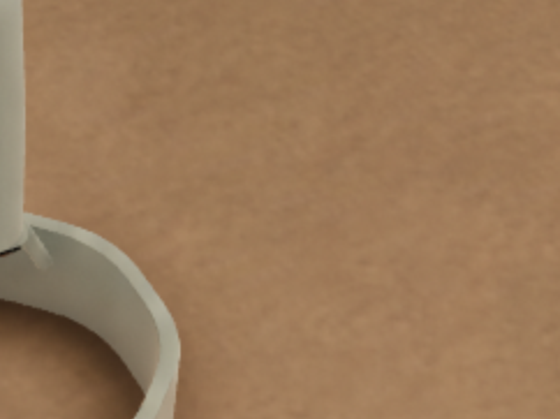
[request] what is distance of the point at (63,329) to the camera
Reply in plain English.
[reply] Roughly 70.6 centimetres.
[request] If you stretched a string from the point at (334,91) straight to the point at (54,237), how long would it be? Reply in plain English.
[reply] ~11.9 centimetres
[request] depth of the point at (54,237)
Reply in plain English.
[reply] Maybe 68.9 centimetres.
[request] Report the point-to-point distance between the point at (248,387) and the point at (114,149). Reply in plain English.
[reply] Approximately 8.8 centimetres.
